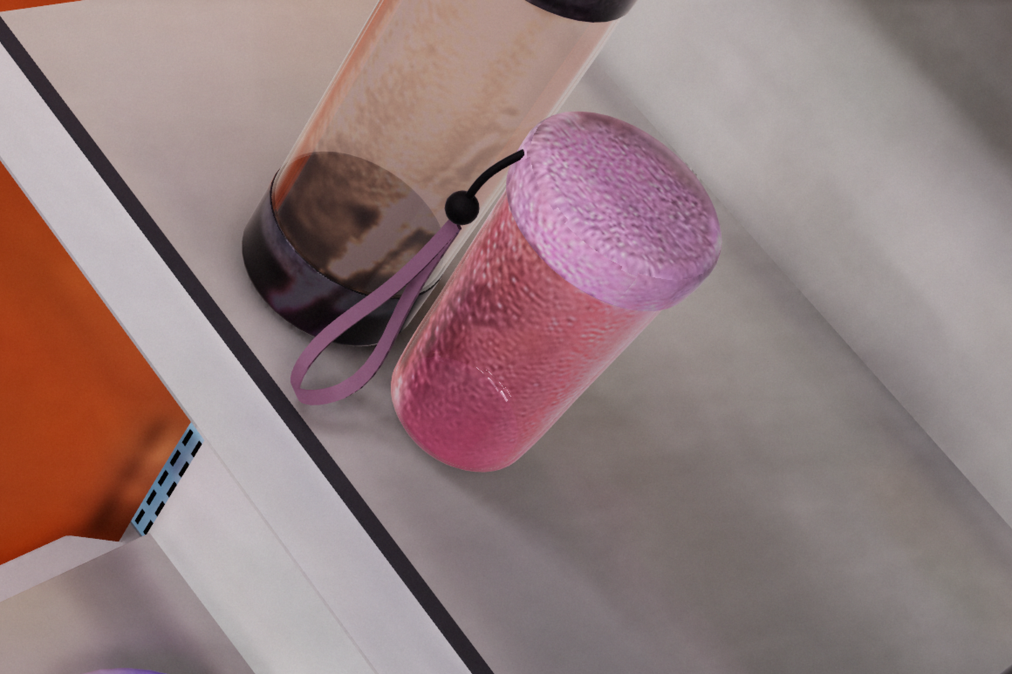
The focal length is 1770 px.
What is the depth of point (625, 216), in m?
0.584
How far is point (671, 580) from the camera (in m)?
0.684
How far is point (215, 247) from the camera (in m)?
0.673
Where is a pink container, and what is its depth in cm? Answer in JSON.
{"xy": [486, 349], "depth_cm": 61.4}
